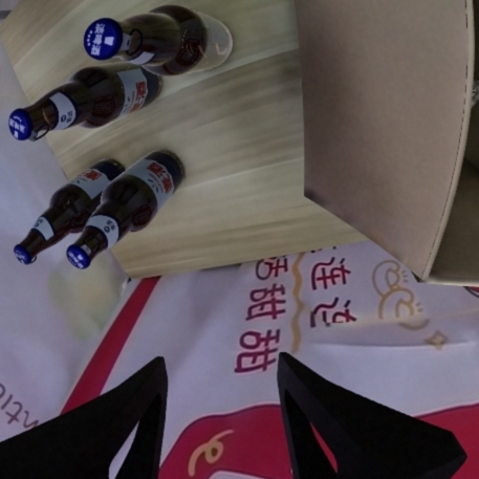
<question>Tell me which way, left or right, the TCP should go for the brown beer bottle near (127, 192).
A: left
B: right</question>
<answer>A: left</answer>
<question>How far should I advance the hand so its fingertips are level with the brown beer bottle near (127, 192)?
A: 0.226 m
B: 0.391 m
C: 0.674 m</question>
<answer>A: 0.226 m</answer>
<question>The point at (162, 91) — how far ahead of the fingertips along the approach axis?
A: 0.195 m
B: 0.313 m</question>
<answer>B: 0.313 m</answer>
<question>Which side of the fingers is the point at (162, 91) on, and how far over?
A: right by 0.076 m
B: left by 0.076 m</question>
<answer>B: left by 0.076 m</answer>
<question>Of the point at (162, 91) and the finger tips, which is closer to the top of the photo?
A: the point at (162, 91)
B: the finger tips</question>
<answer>A: the point at (162, 91)</answer>
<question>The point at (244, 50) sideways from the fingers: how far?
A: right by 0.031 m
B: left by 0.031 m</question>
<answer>A: right by 0.031 m</answer>
